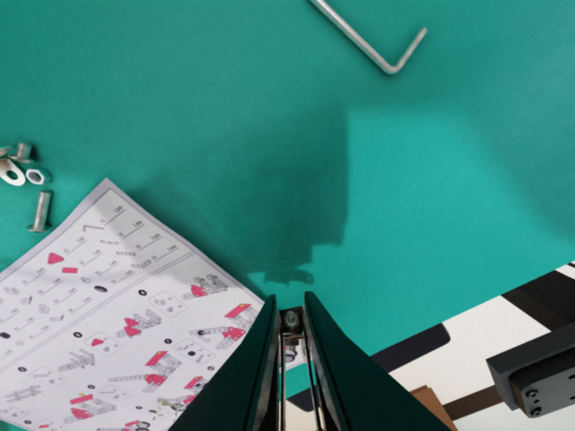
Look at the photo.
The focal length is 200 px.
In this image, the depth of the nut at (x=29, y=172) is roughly 8 cm.
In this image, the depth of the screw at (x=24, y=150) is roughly 8 cm.
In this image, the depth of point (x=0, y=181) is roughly 9 cm.
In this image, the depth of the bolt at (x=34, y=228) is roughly 9 cm.
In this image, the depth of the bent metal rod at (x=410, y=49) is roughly 8 cm.
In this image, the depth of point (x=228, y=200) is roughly 10 cm.
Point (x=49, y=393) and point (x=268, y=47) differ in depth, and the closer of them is point (x=268, y=47).
